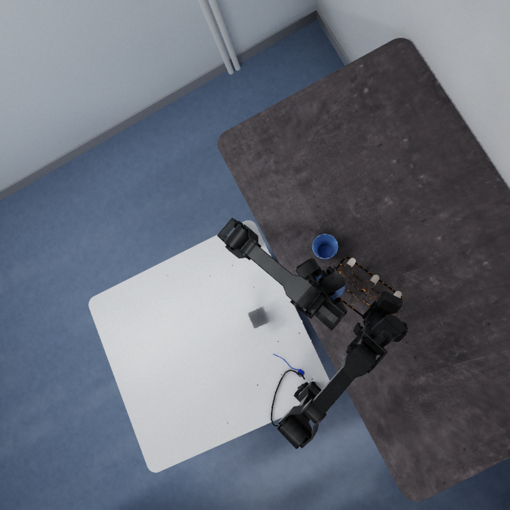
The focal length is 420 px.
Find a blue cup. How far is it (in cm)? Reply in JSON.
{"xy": [325, 246], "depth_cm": 147.9}
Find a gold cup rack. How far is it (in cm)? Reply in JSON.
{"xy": [350, 263], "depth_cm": 131.4}
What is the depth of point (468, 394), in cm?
134.0
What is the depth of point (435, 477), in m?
1.32
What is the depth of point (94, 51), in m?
1.94
